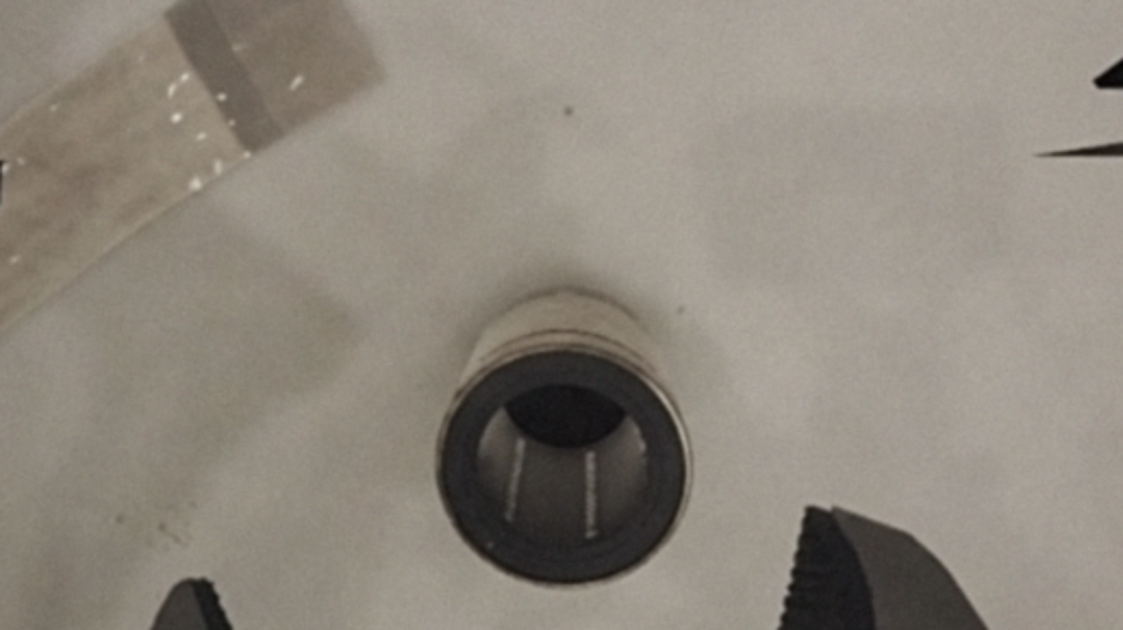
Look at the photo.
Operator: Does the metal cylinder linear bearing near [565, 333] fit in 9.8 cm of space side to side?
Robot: yes
